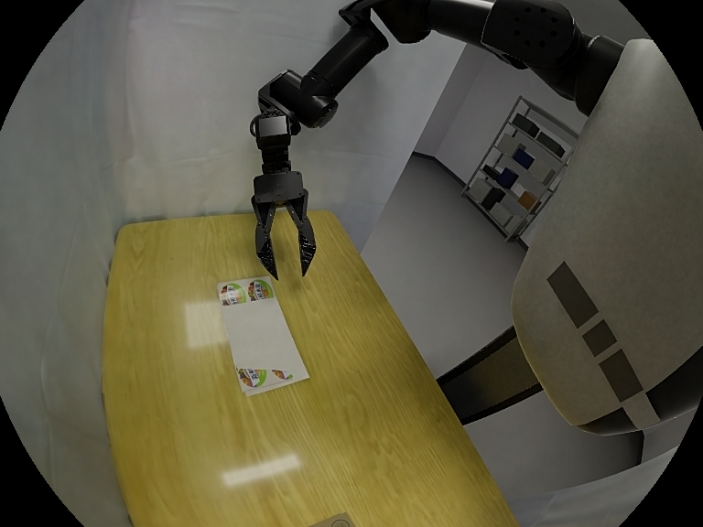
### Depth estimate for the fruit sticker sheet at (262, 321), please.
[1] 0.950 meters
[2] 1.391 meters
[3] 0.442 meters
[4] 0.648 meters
[3]

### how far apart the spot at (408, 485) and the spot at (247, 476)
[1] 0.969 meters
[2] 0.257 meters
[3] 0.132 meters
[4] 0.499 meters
[2]

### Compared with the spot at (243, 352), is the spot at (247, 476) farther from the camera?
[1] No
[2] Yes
[1]

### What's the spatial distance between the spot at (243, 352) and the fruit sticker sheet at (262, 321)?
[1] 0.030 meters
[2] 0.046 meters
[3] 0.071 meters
[3]

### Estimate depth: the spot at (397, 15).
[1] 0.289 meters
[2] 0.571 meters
[1]

